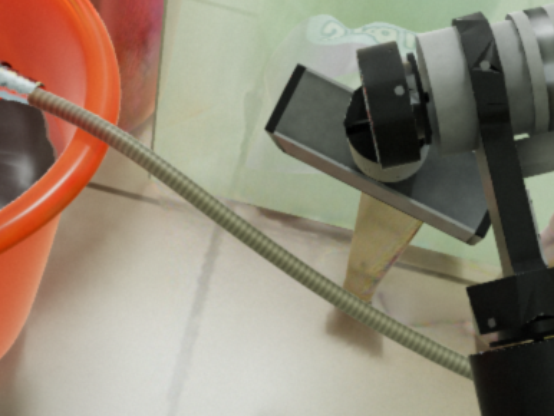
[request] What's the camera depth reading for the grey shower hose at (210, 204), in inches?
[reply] Looks like 24.9 in.
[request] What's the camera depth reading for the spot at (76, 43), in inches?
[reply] Looks like 27.8 in.
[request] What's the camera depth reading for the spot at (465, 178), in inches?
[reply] Looks like 22.7 in.
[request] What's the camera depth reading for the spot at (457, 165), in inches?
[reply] Looks like 22.7 in.
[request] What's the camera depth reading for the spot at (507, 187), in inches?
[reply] Looks like 16.7 in.
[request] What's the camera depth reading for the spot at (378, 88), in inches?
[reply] Looks like 16.9 in.
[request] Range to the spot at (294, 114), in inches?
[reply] Maybe 23.2 in.
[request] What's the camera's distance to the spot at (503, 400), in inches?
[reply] The camera is 16.1 in from the spot at (503, 400).
